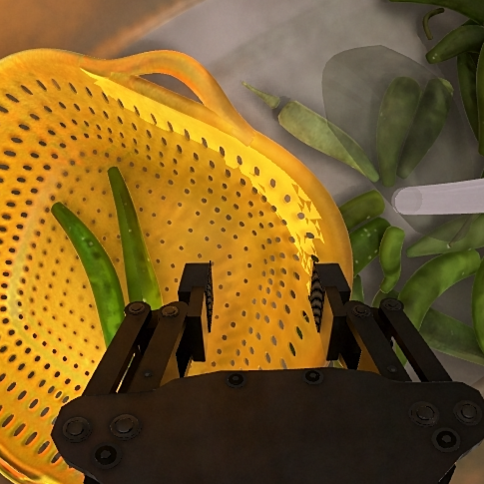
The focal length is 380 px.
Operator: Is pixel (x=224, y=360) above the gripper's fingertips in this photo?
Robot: no
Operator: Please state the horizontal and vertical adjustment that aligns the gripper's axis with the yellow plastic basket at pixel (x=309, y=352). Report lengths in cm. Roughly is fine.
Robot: right 2 and down 4
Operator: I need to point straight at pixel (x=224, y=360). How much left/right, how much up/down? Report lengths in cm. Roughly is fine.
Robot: left 2 and down 10
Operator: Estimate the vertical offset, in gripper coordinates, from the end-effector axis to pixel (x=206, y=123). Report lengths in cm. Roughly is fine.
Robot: up 5
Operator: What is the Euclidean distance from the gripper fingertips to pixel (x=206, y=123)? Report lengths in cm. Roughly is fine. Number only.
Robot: 7
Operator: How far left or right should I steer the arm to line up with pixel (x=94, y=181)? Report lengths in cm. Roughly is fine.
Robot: left 10
